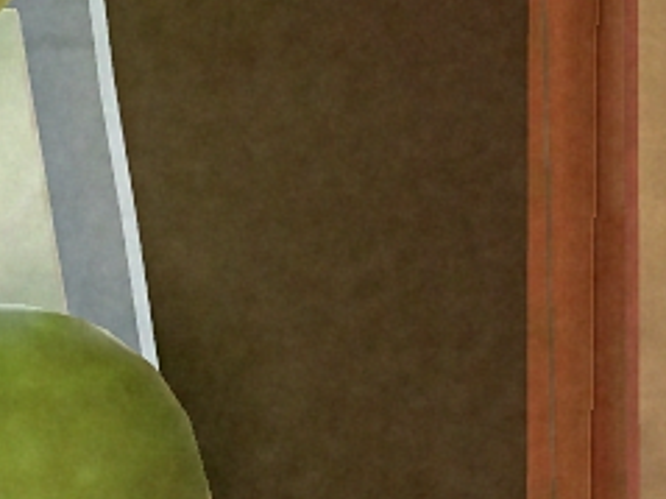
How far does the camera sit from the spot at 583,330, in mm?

86 millimetres

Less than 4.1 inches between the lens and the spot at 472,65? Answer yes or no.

No

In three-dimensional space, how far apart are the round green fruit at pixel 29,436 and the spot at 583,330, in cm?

15.1 centimetres

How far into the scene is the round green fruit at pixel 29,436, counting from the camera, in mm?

226 millimetres

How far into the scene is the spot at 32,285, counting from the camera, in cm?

26.6 centimetres

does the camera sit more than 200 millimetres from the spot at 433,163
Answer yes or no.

Yes

